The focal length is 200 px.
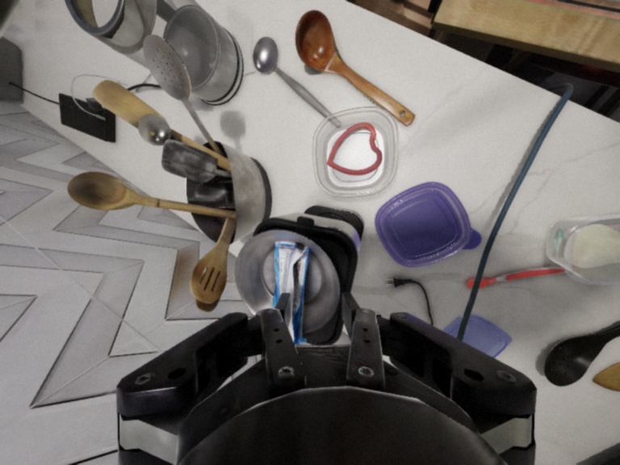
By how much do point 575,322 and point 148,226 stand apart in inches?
38.67

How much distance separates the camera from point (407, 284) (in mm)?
466

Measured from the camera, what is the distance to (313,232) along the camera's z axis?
0.786ft

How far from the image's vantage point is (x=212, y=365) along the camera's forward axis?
3.53 inches

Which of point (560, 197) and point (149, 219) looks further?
point (149, 219)

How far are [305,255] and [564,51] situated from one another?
75.5 cm

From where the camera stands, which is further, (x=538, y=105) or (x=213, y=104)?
(x=213, y=104)

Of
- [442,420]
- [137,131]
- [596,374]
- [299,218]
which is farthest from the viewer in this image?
[137,131]

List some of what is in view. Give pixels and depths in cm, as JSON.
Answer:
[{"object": "purple-blue lid", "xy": [410, 245], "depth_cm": 44.2}, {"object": "grey turner", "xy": [186, 167], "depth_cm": 37.8}, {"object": "metal utensil", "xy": [265, 64], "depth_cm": 44.6}]

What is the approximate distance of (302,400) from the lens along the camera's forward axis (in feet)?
0.10

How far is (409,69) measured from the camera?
0.38m

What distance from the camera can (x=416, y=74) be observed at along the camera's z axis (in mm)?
374

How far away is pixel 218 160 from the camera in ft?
1.30

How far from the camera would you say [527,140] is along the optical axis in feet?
1.15

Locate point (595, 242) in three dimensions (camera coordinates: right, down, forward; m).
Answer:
(0.487, 0.017, 0.335)

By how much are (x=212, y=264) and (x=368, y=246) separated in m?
0.34

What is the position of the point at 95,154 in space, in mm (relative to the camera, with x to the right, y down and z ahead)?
(-728, -265, 667)

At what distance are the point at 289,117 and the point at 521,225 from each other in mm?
530
